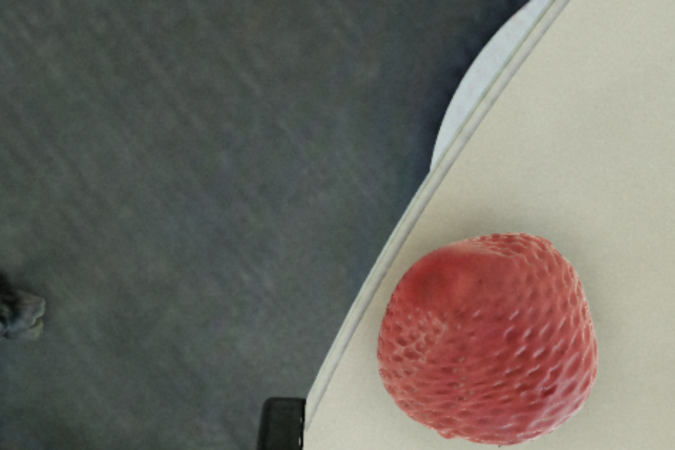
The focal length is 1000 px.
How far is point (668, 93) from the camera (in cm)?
21.6
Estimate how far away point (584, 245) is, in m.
0.229
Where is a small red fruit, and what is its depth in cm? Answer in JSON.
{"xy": [527, 341], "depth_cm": 18.7}
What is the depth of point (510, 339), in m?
0.187
